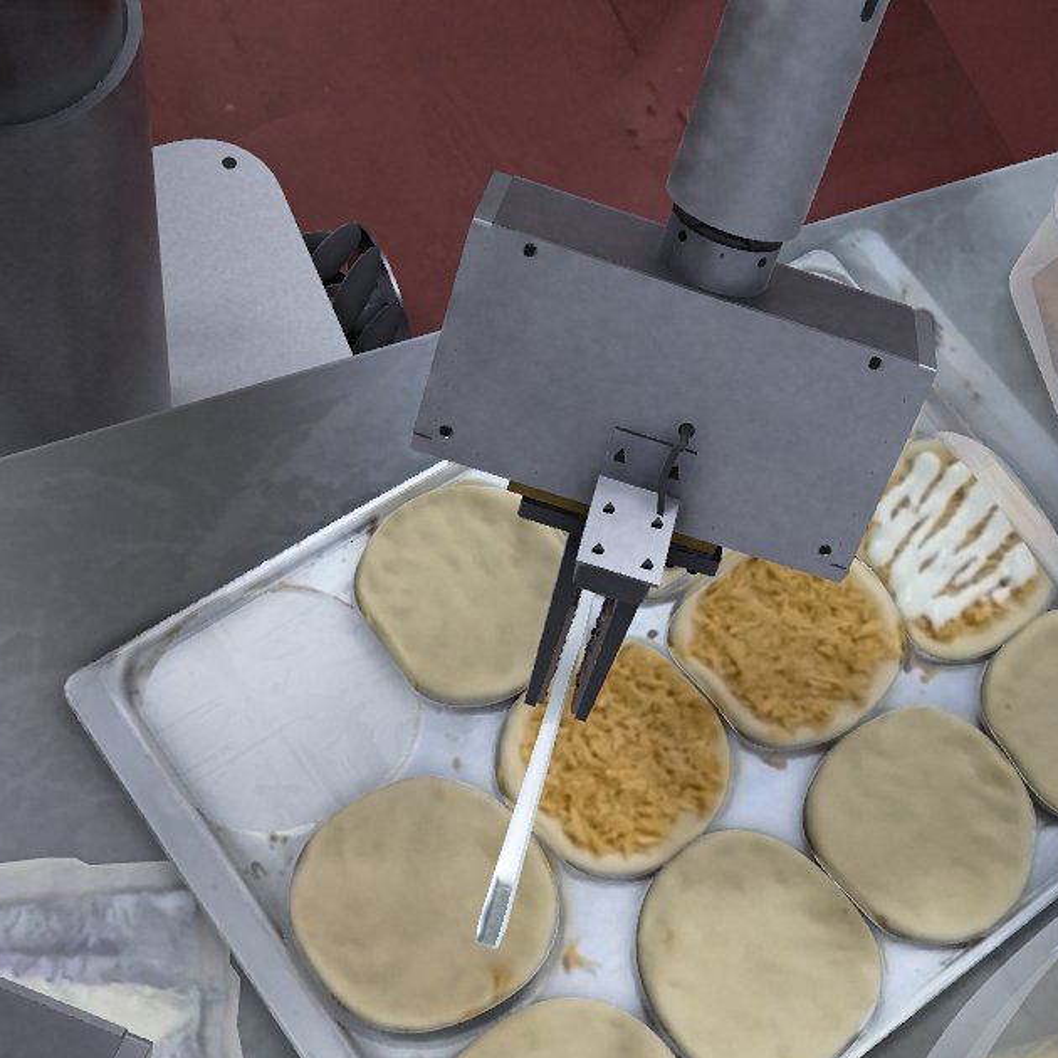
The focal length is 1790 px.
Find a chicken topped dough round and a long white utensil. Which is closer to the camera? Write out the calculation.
Chicken topped dough round: at (822, 677), depth ≈ 80.4 cm
Long white utensil: at (506, 884), depth ≈ 61.9 cm
Comparison: 61.9 < 80.4
Closer: long white utensil
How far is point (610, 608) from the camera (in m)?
0.618
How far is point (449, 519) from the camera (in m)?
0.787
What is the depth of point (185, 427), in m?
0.795
